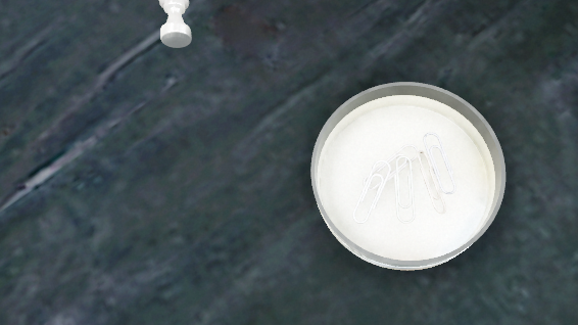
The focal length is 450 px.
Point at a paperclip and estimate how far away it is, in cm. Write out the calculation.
Pixel: (428, 185)
Endpoints: (419, 150), (442, 214)
Span in pixels = sqrt((442 - 419)**2 + (214 - 150)**2) = 68 px
Physical span ~ 2.8 cm
Depth = focal length * physical span / span in pixels = 450 * 2.8 / 68 = 18.5 cm
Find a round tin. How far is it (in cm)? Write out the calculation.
Pixel: (470, 214)
Endpoints: (322, 217), (493, 131)
Span in pixels = sqrt((493 - 322)**2 + (217 - 131)**2) = 191 px
Physical span ~ 7.6 cm
Depth = focal length * physical span / span in pixels = 450 * 7.6 / 191 = 17.9 cm
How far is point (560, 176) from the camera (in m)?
0.184
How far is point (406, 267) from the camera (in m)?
0.169
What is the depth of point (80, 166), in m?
0.212
